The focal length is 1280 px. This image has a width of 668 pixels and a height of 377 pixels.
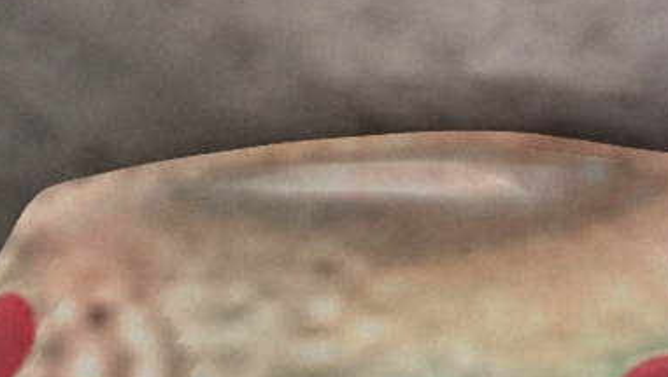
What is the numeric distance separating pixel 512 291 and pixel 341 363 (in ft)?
0.056

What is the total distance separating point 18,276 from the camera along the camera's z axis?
0.119 meters

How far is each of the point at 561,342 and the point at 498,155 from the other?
0.063ft

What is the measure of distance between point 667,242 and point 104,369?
5.1cm

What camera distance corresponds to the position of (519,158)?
119mm

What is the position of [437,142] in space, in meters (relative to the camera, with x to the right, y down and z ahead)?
(0.010, -0.004, 0.119)

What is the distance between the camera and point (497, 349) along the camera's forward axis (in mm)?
110

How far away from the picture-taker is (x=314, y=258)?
0.119 metres

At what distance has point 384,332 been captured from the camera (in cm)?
11.4

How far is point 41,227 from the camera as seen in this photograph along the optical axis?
0.122 meters

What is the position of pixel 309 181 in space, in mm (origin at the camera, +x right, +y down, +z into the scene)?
(-2, -1, 121)

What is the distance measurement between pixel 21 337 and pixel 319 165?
0.031 metres

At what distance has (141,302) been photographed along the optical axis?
0.387 ft

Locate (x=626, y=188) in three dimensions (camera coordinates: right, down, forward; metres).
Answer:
(0.027, 0.000, 0.118)

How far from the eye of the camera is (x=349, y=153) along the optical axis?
0.394 feet

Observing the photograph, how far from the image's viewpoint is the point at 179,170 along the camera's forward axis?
12.3cm
